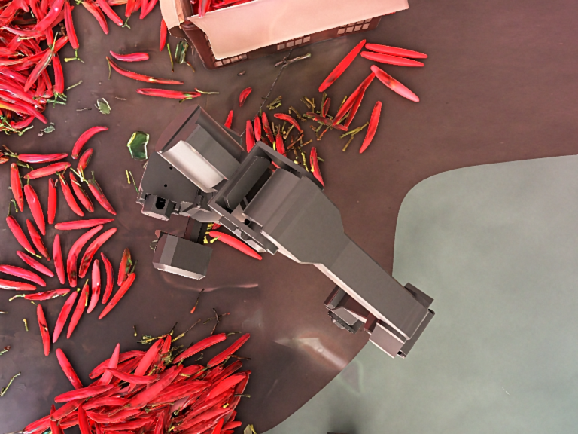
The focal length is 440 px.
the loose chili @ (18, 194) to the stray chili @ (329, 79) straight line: 74.1 cm
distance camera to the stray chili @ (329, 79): 101.1 cm
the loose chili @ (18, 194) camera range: 97.0 cm
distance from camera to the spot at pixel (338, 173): 98.7 cm
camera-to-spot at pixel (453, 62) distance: 103.4 cm
